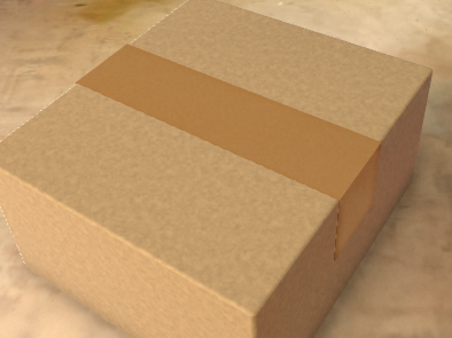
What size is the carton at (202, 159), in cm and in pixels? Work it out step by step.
Actual size ~ 21.7 cm
Endpoints: (102, 318), (289, 23)
Apparent size = sqrt((289 - 102)**2 + (318 - 23)**2) = 349 px
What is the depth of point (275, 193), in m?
0.321
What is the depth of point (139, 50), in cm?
42.1
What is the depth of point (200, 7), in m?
0.458
